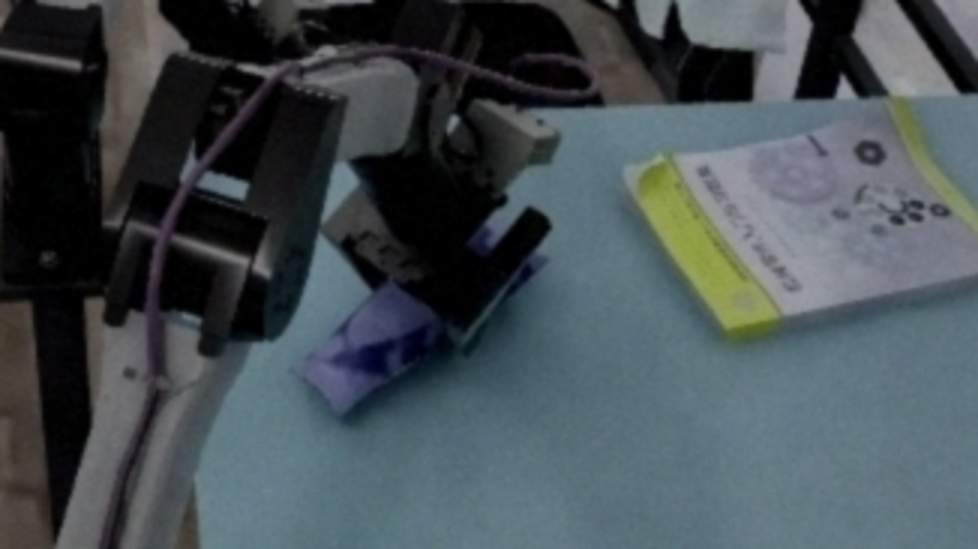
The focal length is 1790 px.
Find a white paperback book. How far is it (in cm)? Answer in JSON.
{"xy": [793, 244], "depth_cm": 138.7}
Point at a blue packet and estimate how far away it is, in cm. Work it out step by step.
Location: (340, 370)
Edges: (342, 321), (392, 375)
Size in pixels = √((392 − 342)² + (375 − 321)²) = 74 px
Real size ≈ 5.4 cm
Distance = focal length × real size / size in pixels = 1790 × 5.4 / 74 = 130.6 cm
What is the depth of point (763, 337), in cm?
133.0
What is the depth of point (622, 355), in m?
1.308
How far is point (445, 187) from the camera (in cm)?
118.8
